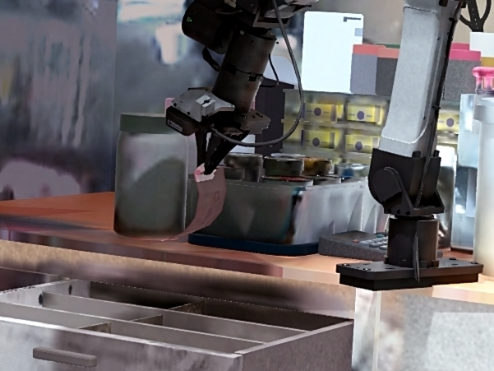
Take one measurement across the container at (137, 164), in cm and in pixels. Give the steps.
Real span ≈ 14.9 cm
Edges: (148, 240), (153, 134)
Apparent span = √((153 − 148)² + (240 − 134)²) = 106 px
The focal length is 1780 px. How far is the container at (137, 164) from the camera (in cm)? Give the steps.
Depth = focal length × real span / apparent span = 1780 × 14.9 / 106 = 250.2 cm
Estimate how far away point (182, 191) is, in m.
2.528
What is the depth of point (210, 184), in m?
2.413
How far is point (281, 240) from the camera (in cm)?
242.0
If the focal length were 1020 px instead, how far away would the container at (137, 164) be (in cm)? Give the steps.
Depth = focal length × real span / apparent span = 1020 × 14.9 / 106 = 143.4 cm
